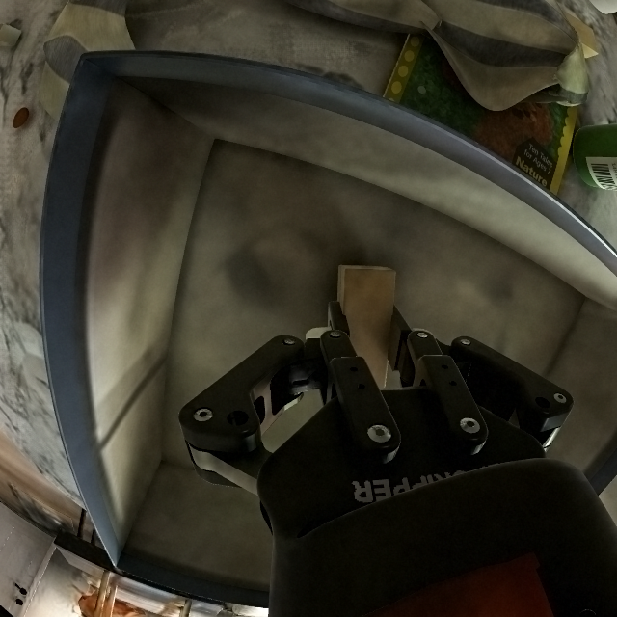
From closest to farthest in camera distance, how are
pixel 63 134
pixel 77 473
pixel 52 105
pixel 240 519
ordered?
pixel 63 134, pixel 77 473, pixel 52 105, pixel 240 519

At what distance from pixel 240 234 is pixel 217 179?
3.4 centimetres

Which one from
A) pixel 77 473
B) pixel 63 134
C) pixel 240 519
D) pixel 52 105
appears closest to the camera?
pixel 63 134

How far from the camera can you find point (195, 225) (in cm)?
16.5

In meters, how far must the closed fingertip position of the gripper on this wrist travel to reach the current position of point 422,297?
0.047

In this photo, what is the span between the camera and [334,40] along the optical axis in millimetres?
129

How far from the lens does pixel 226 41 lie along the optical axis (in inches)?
4.99

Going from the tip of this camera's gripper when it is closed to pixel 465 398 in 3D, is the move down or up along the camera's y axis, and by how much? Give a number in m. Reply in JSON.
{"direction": "down", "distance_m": 0.021}

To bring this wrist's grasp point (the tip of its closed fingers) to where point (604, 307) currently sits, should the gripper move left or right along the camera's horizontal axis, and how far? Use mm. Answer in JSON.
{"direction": "right", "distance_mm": 206}

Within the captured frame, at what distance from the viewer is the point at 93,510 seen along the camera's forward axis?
0.335ft

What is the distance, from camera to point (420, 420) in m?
0.081

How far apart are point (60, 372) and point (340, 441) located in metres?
0.088

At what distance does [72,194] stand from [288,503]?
92 millimetres

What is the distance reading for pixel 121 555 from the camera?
0.139 metres

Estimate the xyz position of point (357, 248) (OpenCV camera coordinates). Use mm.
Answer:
(28, -34, 172)

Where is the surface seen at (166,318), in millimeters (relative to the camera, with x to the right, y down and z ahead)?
(-86, 6, 174)

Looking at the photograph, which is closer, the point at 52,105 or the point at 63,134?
the point at 63,134

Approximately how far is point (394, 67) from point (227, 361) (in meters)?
0.210

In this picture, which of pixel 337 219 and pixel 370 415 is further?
pixel 337 219

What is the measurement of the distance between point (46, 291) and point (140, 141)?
0.186 ft

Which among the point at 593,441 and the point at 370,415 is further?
the point at 593,441

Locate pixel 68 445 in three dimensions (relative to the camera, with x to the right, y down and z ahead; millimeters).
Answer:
(-89, 51, 82)

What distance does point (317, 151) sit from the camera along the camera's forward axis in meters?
0.118

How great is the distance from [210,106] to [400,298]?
14.8cm

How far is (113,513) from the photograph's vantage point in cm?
12.8

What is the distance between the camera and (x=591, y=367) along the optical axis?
166mm

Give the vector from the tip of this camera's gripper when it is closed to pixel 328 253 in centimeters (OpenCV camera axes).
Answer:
(-1.7, -3.7, 0.4)
